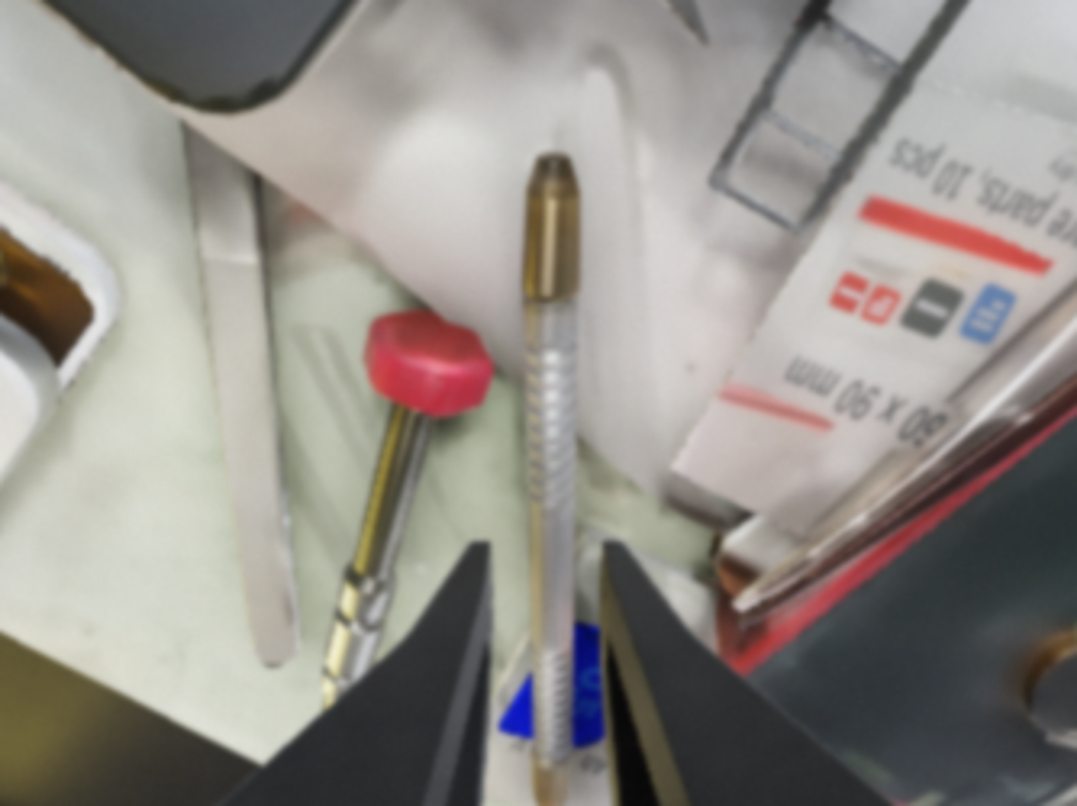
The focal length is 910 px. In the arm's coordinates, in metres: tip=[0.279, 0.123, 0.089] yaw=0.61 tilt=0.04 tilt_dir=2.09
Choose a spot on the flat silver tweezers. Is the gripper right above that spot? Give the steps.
Flat silver tweezers: at (249, 391)
Spot straight below the gripper: (545, 544)
Gap right in the picture ≈ -0.047 m
Gap up in the picture ≈ 0.022 m
Picture right, in the arm's axes = (cos(yaw), sin(yaw)) = (cos(0.61), sin(0.61)) = (0.820, 0.573)
Picture up, in the arm's axes = (-sin(yaw), cos(yaw)) = (-0.573, 0.820)
Move = gap right * picture right + gap up * picture up = -0.047 * (0.820, 0.573) + 0.022 * (-0.573, 0.820) = (-0.051, -0.009) m
Goal = tip + move = (0.279, 0.123) + (-0.051, -0.009) = (0.228, 0.114) m
Length of the move = sqrt((-0.051)^2 + (-0.009)^2) = 0.052 m
Lined up (within 0.02 m)? 0.052 >= 0.02, so no
